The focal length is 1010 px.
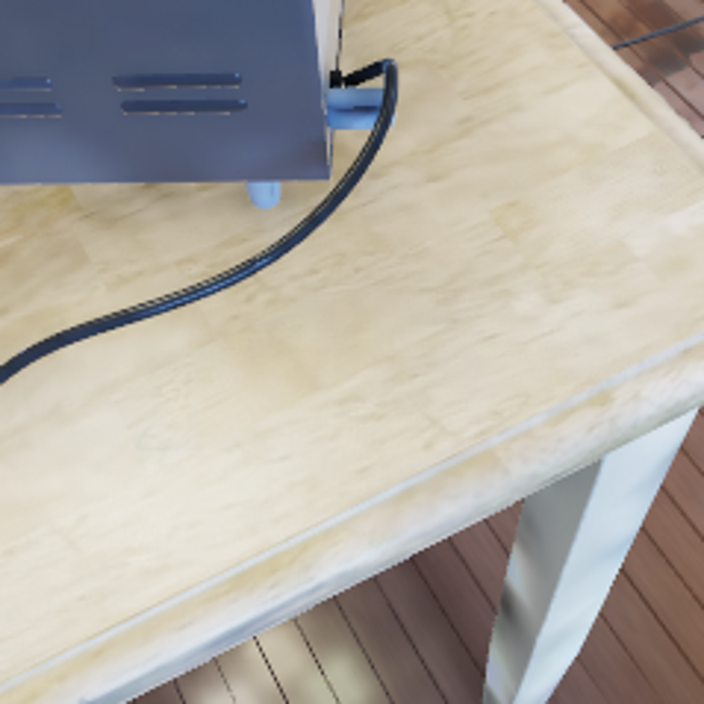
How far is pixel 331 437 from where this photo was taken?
0.379 meters

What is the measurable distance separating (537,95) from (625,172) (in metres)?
0.059

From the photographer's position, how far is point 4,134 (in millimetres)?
403

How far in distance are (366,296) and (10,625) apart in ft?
0.615

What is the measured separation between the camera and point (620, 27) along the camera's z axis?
1.858 m

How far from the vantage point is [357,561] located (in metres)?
0.357

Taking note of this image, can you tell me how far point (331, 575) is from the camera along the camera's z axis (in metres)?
0.354

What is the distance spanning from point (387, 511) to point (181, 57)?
179 mm

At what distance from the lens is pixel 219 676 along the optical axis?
123.3 cm

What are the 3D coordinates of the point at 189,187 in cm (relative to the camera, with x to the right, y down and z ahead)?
(-7.2, -7.2, 45.4)

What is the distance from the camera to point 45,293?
425 mm

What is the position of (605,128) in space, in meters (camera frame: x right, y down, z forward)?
(0.111, -0.097, 0.460)

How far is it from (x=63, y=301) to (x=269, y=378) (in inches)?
3.85

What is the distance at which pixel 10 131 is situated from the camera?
40.2 centimetres

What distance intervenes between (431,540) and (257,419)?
8.0 centimetres

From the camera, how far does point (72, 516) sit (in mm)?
365

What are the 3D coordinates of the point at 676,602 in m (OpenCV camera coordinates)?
(0.407, 0.317, 1.260)
